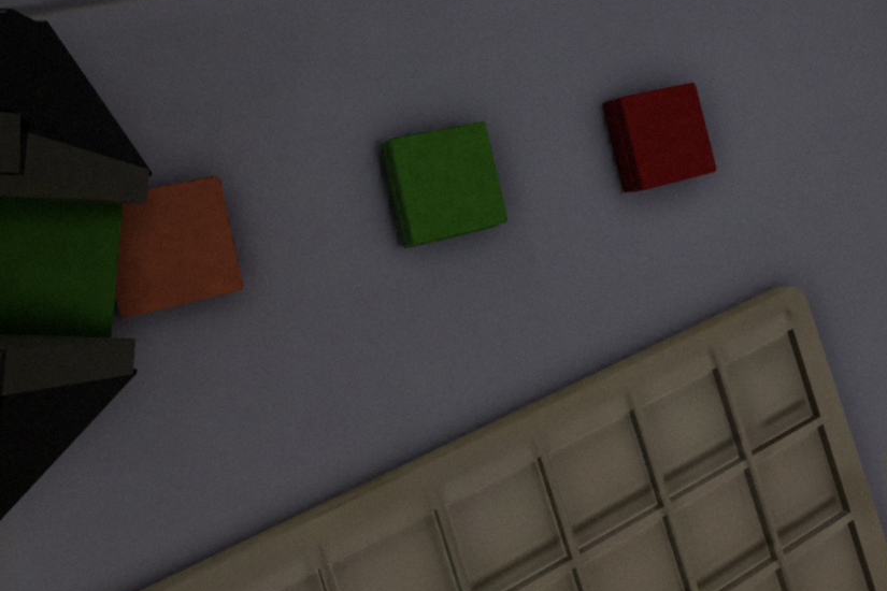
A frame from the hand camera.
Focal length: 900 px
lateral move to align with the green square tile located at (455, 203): 6.0 cm right.
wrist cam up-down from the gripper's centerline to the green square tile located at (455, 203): 1.7 cm up.
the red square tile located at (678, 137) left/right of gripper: Right.
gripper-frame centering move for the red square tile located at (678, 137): 11.8 cm right, 3.9 cm up.
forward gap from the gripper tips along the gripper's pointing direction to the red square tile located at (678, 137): 9.7 cm.
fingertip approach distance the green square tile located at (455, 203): 6.4 cm.
